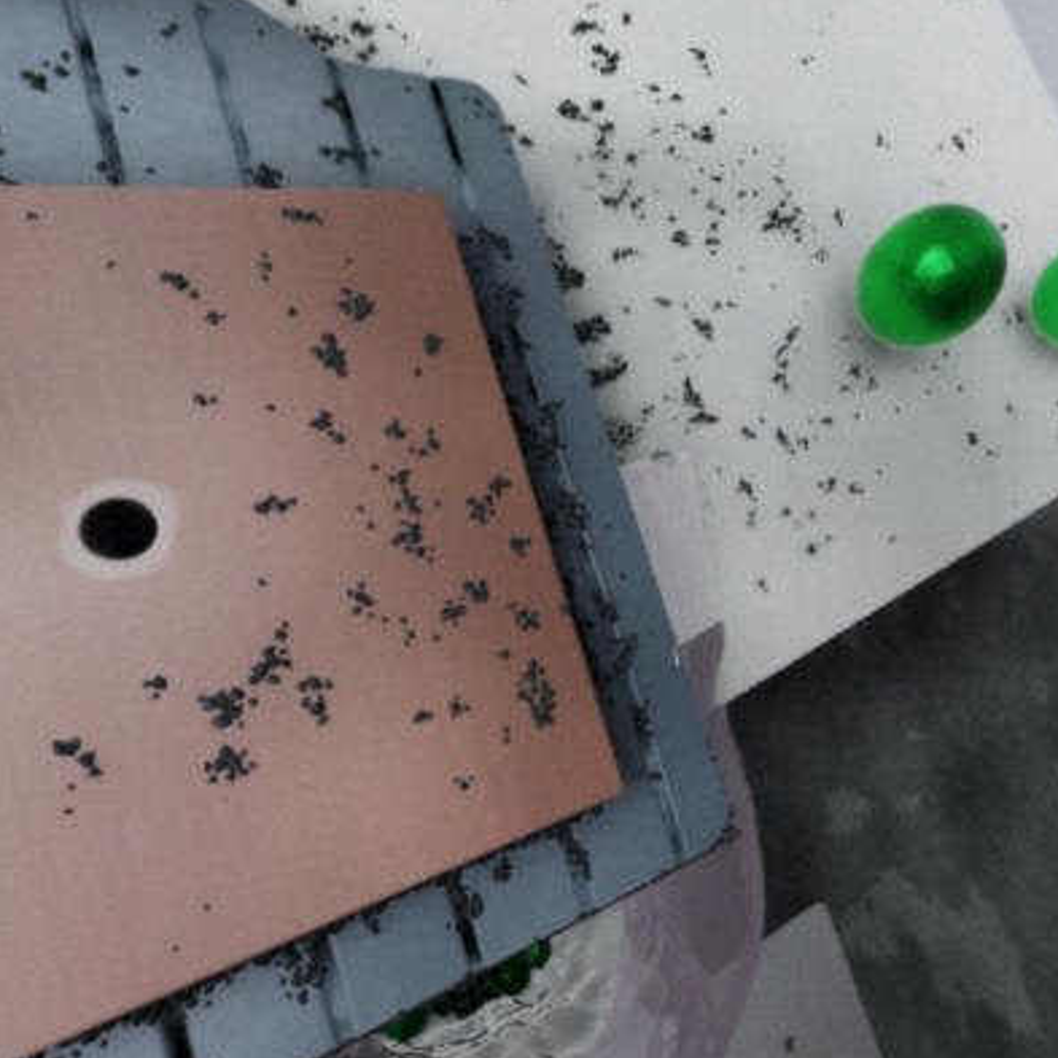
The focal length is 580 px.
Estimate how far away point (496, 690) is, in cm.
9.1
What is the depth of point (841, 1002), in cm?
54.3
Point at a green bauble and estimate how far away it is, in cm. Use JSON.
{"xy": [908, 262], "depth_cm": 15.8}
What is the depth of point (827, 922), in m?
0.555
